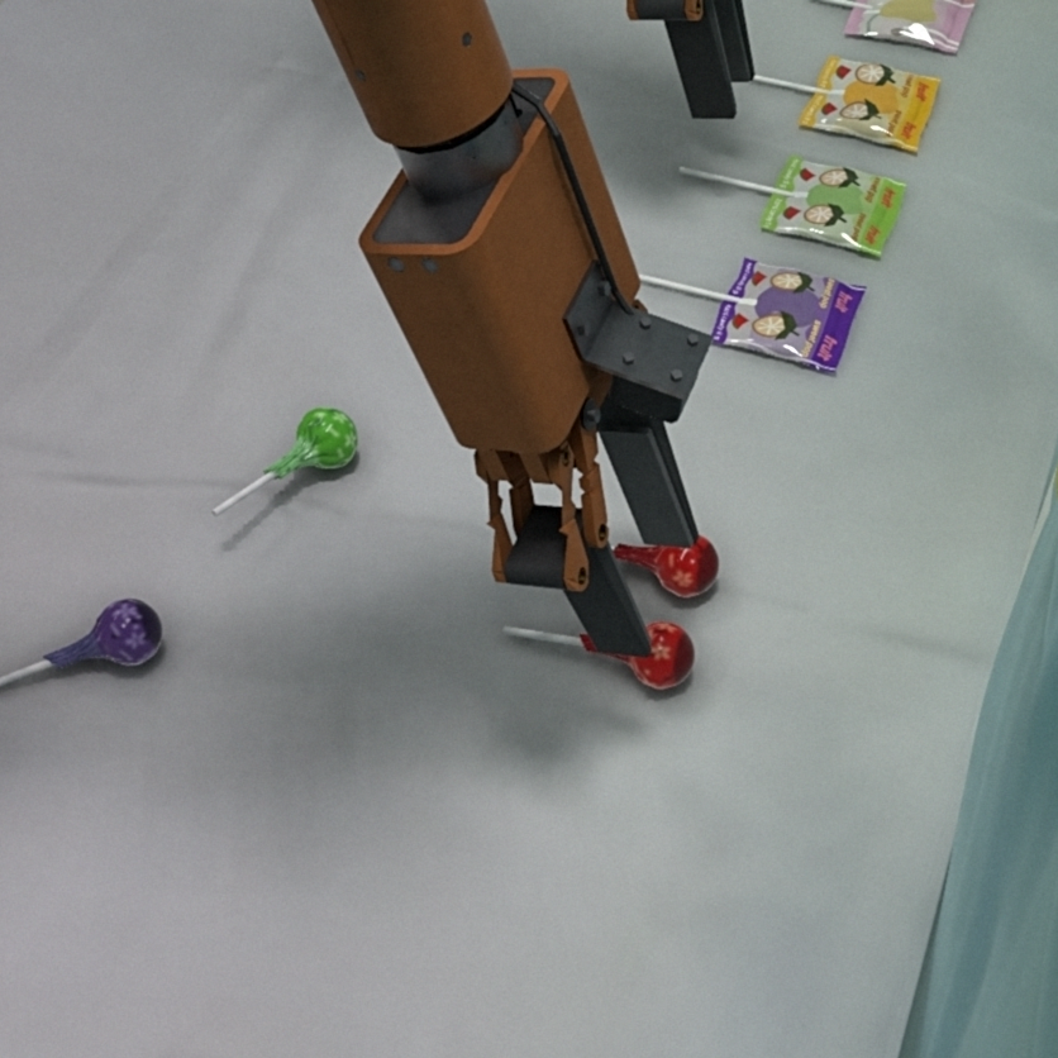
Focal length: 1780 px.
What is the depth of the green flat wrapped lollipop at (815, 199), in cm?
87.4
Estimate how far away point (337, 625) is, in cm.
72.6
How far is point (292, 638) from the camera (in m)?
0.722
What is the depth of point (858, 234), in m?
0.847
